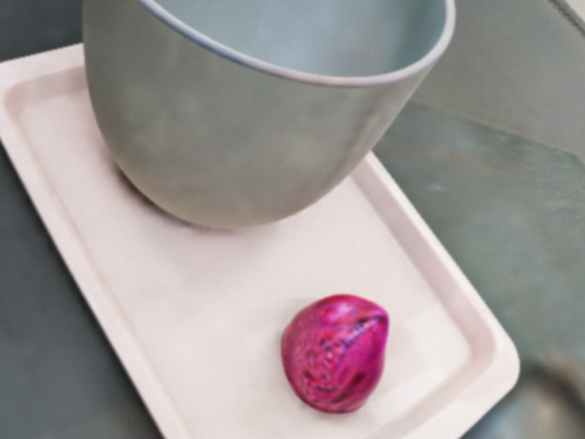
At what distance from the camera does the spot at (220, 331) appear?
I'd estimate 28.5cm.
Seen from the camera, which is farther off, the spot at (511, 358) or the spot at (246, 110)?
Looks like the spot at (511, 358).
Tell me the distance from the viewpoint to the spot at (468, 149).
39.6cm, roughly.
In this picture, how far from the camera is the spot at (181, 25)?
Depth: 20.9cm.
